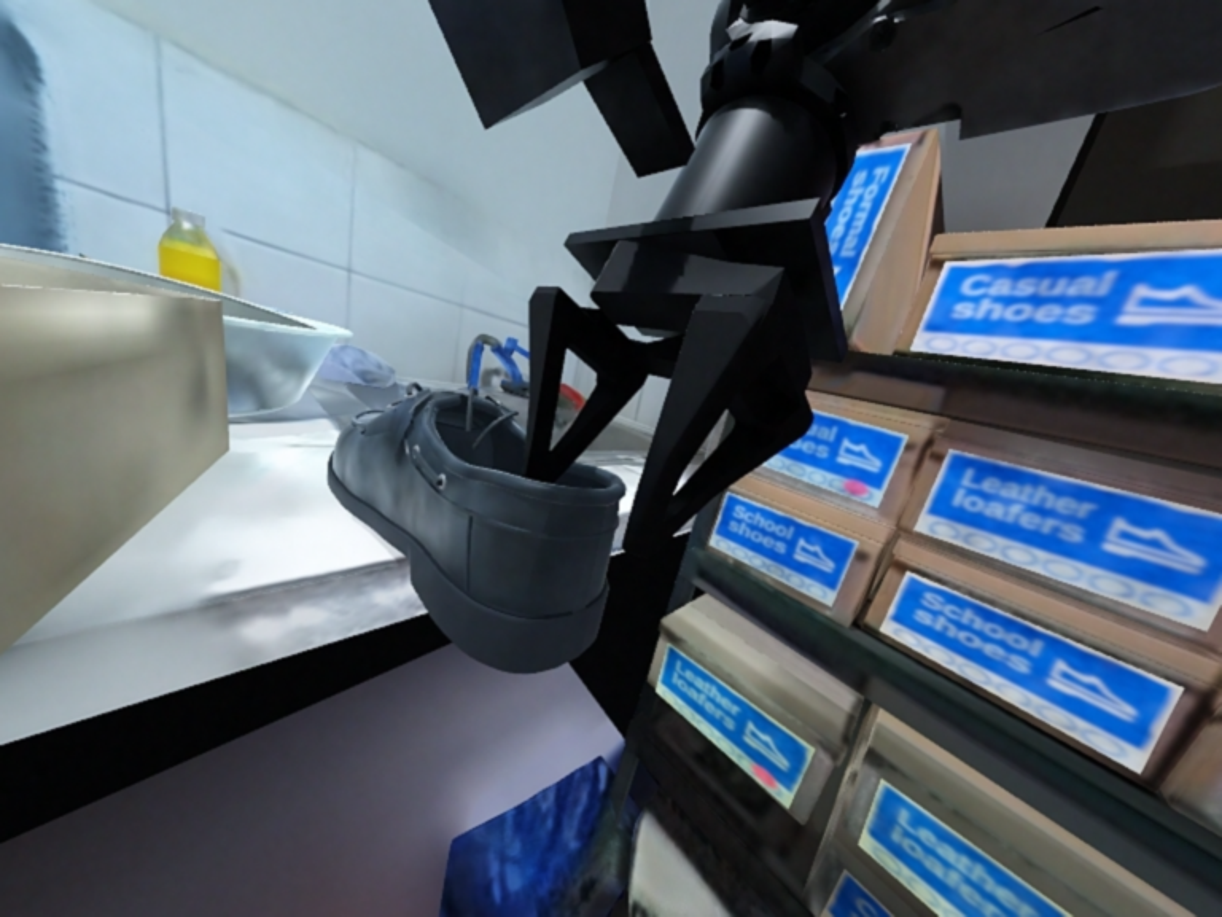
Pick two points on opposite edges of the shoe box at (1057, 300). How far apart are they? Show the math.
Real span ≈ 9.1 cm
Endpoints: (1057, 228), (1057, 375)
Apparent span = 375 - 228 = 147 px
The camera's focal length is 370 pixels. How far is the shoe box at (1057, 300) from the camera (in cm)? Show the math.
Depth = focal length * real span / apparent span = 370 * 9.1 / 147 = 22.9 cm
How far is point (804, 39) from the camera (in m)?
0.133
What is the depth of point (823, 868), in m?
0.312
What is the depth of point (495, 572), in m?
0.137
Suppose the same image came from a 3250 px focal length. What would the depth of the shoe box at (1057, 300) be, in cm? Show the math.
Depth = focal length * real span / apparent span = 3250 * 9.1 / 147 = 201.2 cm
